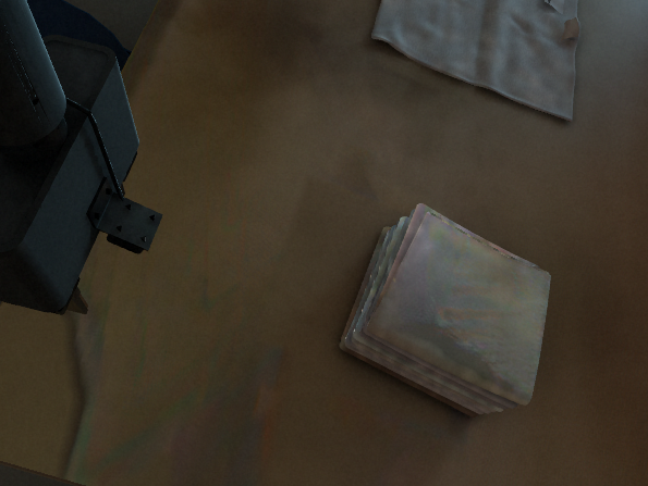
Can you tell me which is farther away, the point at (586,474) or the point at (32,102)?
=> point at (586,474)
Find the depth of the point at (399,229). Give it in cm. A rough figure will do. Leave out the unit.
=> 67
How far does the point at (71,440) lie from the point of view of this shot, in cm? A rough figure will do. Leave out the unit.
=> 55
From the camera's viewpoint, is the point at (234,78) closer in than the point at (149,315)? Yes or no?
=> no
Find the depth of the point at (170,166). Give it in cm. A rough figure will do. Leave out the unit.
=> 68
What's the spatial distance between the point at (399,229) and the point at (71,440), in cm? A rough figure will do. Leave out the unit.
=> 37
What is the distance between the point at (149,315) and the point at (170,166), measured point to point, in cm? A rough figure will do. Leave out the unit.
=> 17
